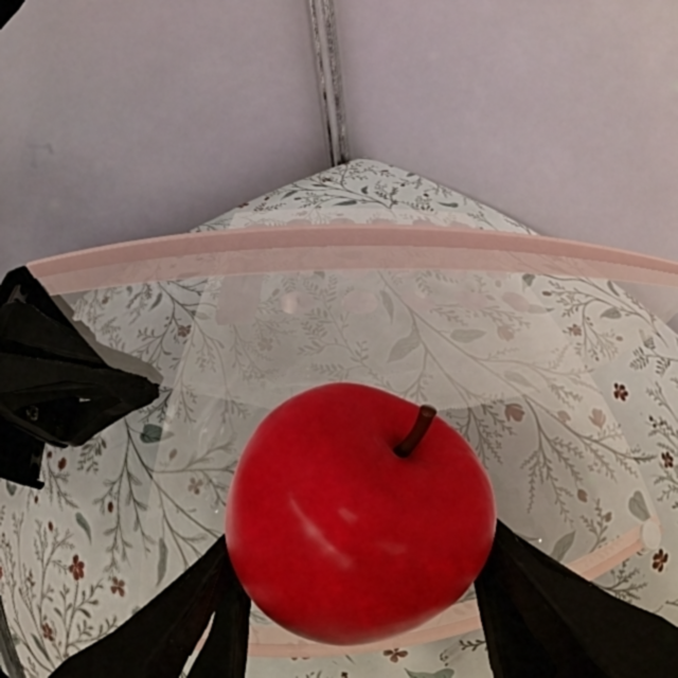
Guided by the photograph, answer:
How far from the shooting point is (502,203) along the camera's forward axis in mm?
374

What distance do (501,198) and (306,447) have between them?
0.427m

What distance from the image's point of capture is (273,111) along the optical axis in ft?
1.450

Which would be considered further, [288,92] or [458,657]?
[288,92]

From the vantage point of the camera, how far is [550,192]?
307mm

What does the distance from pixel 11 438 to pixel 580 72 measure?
50.3 cm

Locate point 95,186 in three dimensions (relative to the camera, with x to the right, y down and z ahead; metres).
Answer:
(-0.339, -0.212, 0.342)

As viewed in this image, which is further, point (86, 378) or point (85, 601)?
point (85, 601)

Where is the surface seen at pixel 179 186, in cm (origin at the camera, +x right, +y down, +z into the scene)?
(-24.3, -23.1, 42.9)

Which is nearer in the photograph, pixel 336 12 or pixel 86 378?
pixel 86 378

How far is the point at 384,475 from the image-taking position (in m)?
0.063

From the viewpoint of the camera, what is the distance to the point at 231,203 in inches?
19.88

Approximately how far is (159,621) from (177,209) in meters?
0.527

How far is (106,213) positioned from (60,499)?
38.2cm

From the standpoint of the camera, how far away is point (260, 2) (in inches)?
11.70

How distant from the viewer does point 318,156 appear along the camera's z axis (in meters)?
0.549

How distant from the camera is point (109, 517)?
0.601ft
